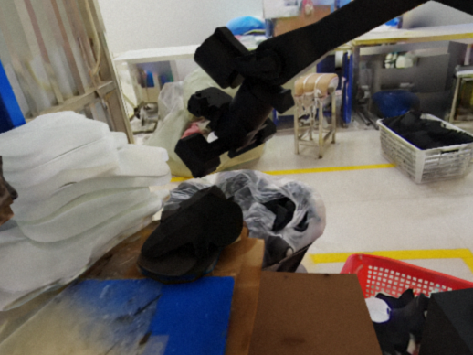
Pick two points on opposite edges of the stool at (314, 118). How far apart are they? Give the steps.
Actual span ~ 50.8 cm
Edge pixels: (314, 145), (316, 73)
Apparent span = sqrt((316 - 314)**2 + (145 - 73)**2) = 72 px
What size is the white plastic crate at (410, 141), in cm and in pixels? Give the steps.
Actual span ~ 58.5 cm
Edge pixels: (379, 127), (466, 168)
Apparent span = sqrt((466 - 379)**2 + (168 - 127)**2) = 96 px
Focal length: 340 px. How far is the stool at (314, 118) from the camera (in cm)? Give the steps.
Distance = focal length * actual span / apparent span = 340 * 50.8 / 72 = 239.9 cm
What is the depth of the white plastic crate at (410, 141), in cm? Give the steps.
Distance = focal length * actual span / apparent span = 340 * 58.5 / 96 = 207.2 cm
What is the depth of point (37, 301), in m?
0.54
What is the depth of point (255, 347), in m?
0.55
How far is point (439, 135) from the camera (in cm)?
206.3
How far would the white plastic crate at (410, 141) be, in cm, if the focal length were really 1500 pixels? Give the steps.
Distance = focal length * actual span / apparent span = 1500 * 58.5 / 96 = 914.1 cm
